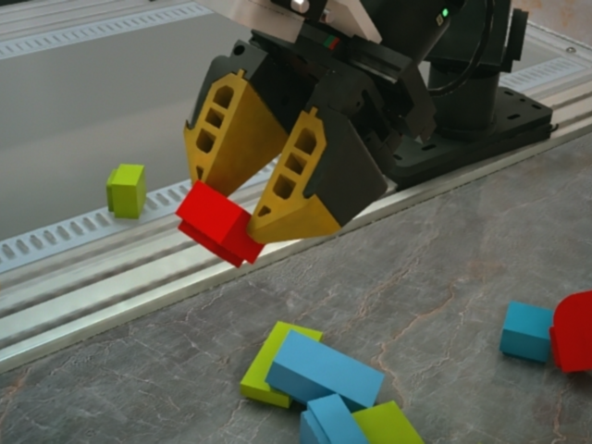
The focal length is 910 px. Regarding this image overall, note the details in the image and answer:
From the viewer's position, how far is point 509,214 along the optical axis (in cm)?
74.6

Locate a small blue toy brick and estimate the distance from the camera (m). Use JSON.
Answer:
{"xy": [534, 327], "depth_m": 0.586}

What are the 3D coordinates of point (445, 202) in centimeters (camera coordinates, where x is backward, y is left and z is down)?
(-75.9, -12.5, -1.7)

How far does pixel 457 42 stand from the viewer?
739mm

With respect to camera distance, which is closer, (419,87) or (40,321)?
(419,87)

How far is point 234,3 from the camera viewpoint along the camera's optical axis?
0.357 m

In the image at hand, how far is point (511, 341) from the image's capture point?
58.8cm

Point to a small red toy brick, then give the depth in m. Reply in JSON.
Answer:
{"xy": [224, 240], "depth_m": 0.405}

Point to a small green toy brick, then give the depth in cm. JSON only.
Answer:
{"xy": [125, 199], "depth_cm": 71.0}

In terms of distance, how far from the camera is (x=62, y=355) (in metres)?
0.588

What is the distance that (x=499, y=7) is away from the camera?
0.717 meters

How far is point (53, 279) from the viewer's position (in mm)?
657

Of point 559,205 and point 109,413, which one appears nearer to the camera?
point 109,413

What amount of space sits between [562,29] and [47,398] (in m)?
0.792

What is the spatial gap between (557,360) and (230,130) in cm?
27.8

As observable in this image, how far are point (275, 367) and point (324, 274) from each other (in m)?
0.149

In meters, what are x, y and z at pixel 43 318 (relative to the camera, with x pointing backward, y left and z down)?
(-0.620, 0.171, 0.066)

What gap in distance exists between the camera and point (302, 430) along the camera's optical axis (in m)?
0.516

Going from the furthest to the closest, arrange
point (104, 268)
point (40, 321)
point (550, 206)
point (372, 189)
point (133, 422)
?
point (550, 206)
point (104, 268)
point (40, 321)
point (133, 422)
point (372, 189)

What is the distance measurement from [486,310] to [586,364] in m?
0.097
